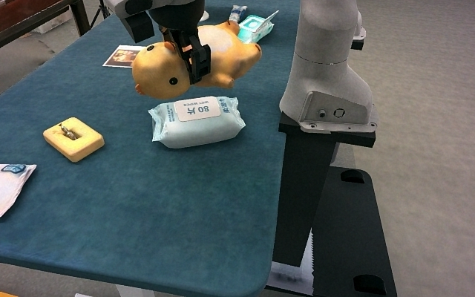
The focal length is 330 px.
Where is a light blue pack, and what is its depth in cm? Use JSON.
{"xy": [182, 131], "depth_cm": 65.8}
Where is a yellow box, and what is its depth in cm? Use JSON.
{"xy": [73, 148], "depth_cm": 63.4}
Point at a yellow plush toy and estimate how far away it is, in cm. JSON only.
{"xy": [154, 70], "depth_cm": 49.1}
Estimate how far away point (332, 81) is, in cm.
65.7
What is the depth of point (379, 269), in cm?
124.1
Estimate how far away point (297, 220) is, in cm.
93.4
